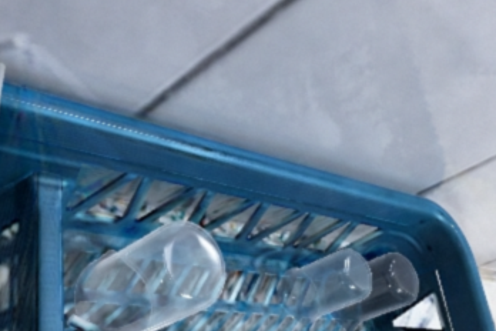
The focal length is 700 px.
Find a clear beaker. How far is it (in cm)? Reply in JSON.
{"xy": [126, 280], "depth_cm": 29.1}
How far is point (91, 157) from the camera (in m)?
0.291
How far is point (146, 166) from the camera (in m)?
0.308
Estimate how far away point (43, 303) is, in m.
0.264
